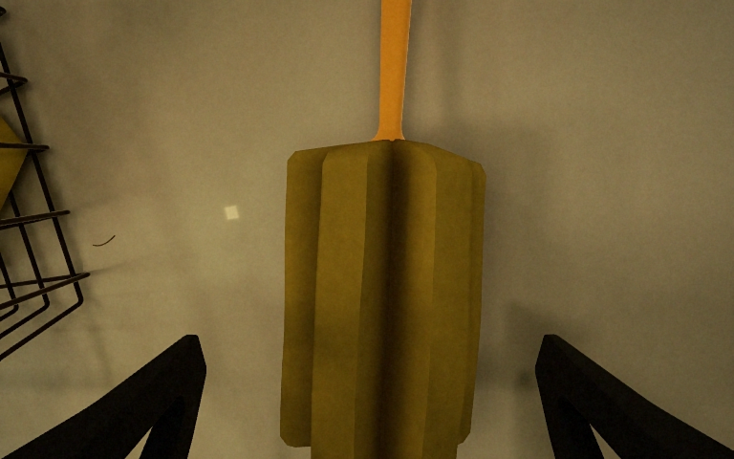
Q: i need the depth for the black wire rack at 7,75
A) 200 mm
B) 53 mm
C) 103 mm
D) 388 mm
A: A
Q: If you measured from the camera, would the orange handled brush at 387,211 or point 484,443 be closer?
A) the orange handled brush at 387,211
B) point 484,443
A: A
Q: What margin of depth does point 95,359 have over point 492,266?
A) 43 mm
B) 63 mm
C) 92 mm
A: C
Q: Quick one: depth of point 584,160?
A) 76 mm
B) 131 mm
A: B
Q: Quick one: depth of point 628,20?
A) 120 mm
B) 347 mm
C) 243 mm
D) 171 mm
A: A
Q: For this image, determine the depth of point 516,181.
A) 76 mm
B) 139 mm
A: B
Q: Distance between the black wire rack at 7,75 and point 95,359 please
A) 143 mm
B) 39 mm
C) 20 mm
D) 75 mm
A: A
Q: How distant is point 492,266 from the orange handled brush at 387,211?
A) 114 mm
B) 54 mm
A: B
